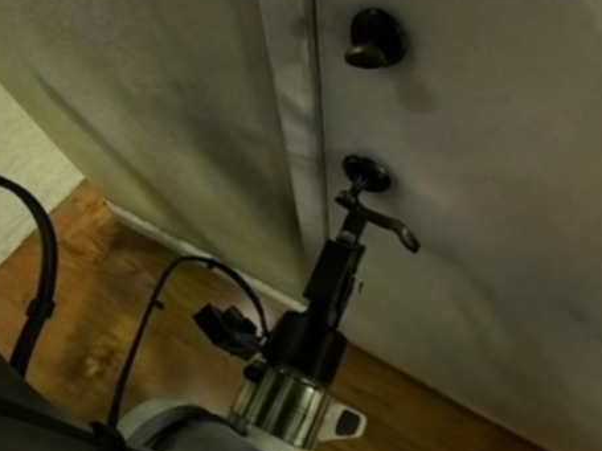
Point (158, 221) vs point (442, 345): is the first one farther from the camera? Answer yes or no. Yes
How far off is point (129, 154) from whoever took this picture? 951 millimetres
Of point (94, 443) and point (461, 434), which has the smaller depth? Point (94, 443)
